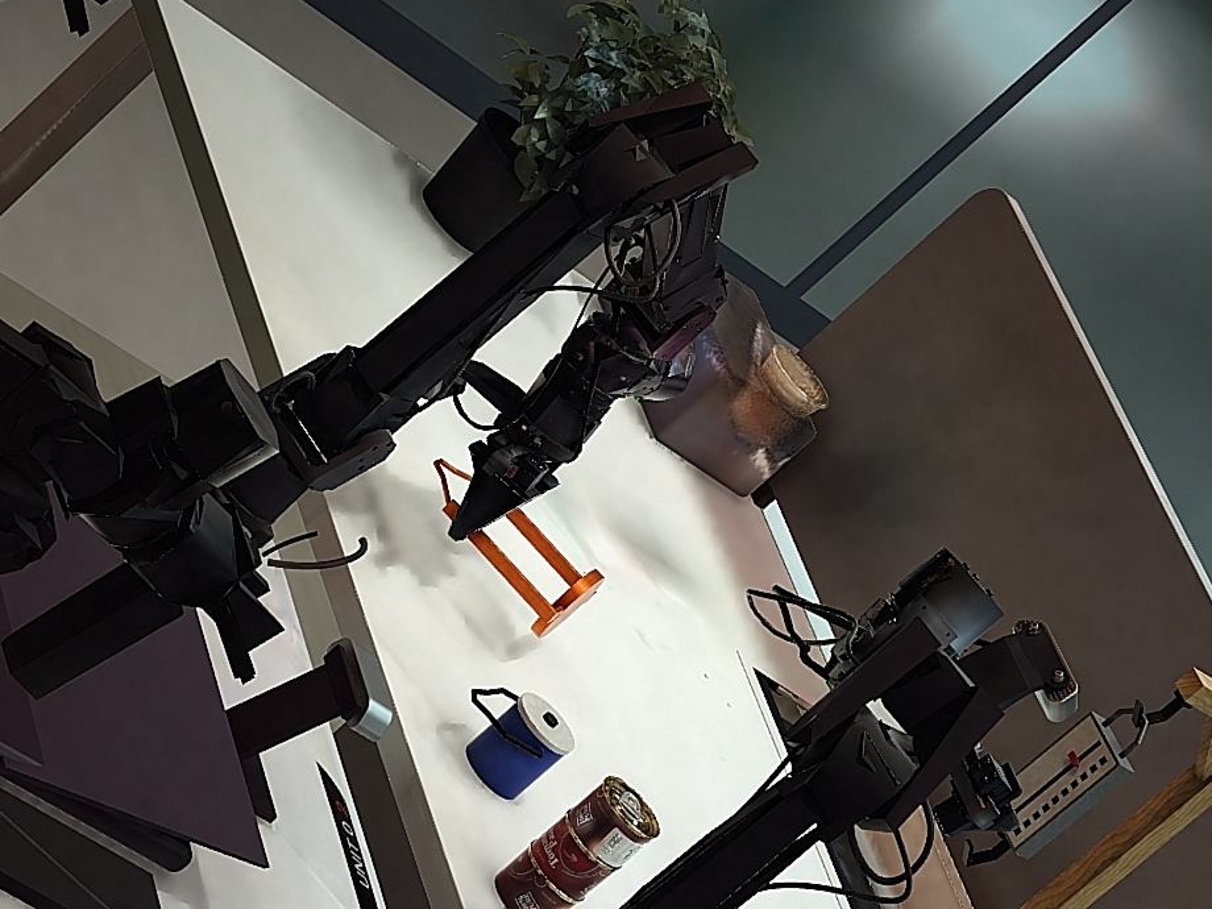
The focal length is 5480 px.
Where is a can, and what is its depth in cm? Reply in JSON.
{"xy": [573, 859], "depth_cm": 379.1}
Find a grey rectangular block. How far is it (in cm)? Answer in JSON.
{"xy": [1063, 772], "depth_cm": 384.2}
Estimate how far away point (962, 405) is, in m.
4.70
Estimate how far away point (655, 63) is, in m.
4.57
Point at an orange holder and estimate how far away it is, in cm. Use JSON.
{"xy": [569, 598], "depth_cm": 410.8}
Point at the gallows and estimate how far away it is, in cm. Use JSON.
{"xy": [1074, 883], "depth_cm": 393.7}
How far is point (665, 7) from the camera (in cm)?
468.9
